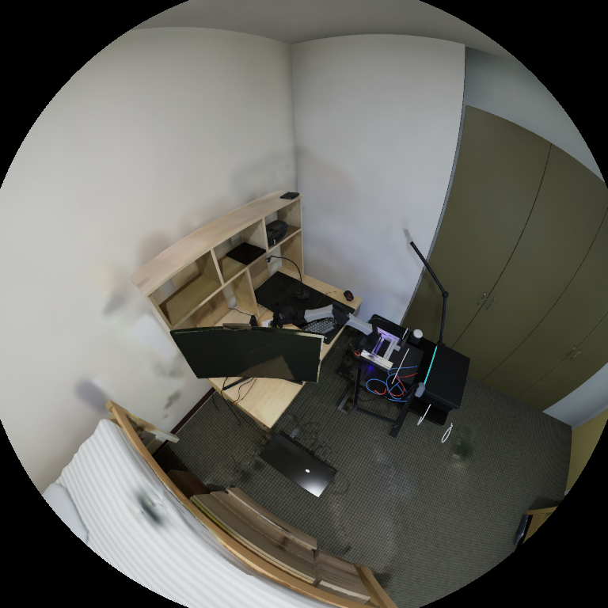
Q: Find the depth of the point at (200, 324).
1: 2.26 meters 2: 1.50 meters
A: 2
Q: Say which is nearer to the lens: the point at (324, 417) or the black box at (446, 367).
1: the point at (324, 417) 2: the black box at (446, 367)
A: 2
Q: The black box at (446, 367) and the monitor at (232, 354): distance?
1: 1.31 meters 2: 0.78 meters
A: 1
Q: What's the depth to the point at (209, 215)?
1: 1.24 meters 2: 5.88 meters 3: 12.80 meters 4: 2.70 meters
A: 1
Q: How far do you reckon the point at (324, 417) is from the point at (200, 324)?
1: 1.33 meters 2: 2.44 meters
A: 1
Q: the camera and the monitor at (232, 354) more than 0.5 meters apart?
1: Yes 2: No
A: 1
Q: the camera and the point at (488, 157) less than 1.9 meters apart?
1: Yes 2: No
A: 1
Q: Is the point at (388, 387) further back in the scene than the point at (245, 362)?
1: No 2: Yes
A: 2
